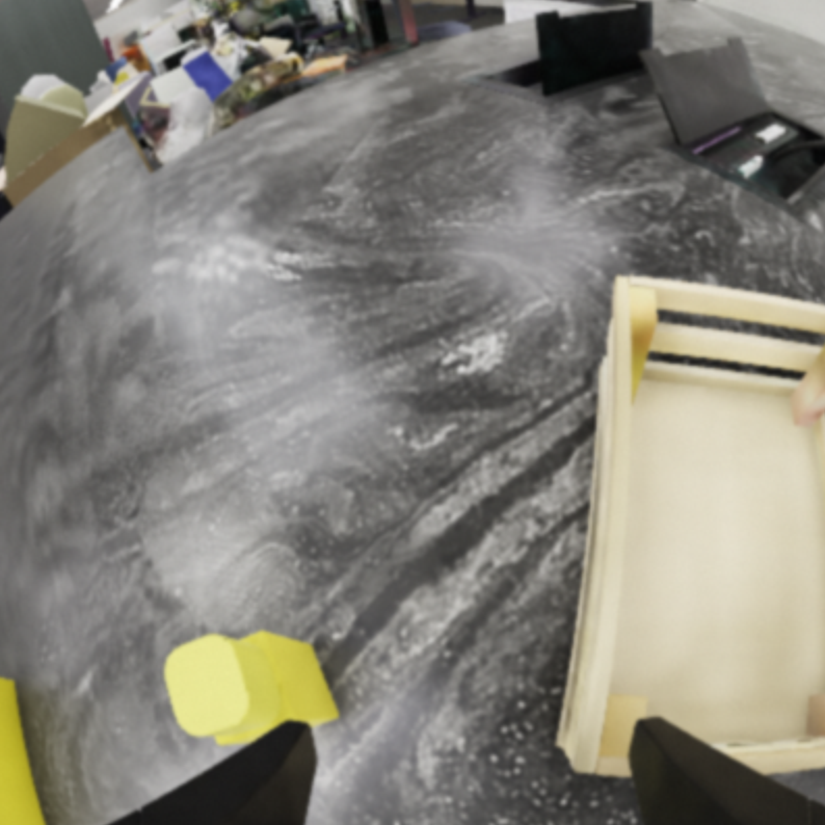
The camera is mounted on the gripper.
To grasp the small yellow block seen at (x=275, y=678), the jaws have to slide left.
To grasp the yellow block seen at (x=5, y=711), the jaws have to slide left.
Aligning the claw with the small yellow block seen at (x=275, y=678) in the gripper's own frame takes 6.0 cm left and 2.7 cm down.
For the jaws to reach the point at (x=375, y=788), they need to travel 3.3 cm left, 8.0 cm down and 6.2 cm forward.
